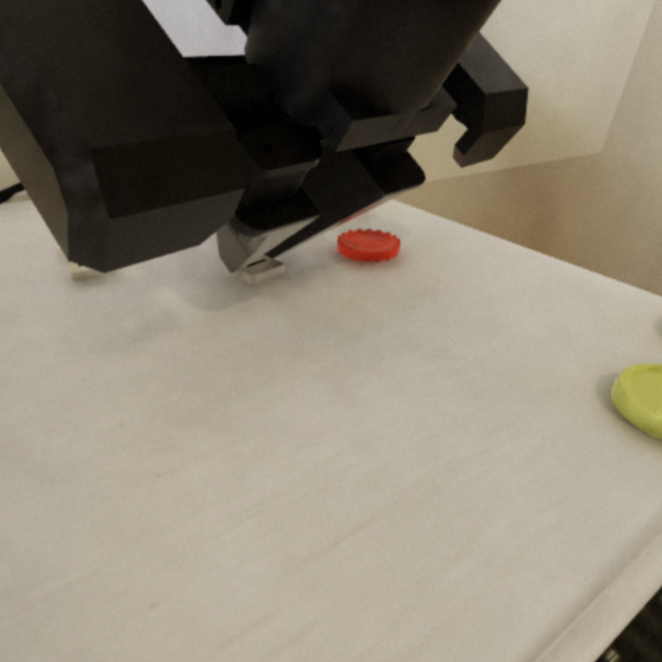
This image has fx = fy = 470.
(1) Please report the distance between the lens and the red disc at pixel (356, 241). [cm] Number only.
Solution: 24.4
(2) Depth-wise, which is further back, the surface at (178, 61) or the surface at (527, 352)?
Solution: surface at (527, 352)
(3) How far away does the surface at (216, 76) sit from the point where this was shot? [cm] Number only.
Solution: 12.2
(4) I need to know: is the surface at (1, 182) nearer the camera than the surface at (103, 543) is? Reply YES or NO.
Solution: NO
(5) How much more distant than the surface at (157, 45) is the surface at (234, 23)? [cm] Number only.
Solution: 2.6
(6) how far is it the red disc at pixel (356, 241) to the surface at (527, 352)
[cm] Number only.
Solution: 10.6
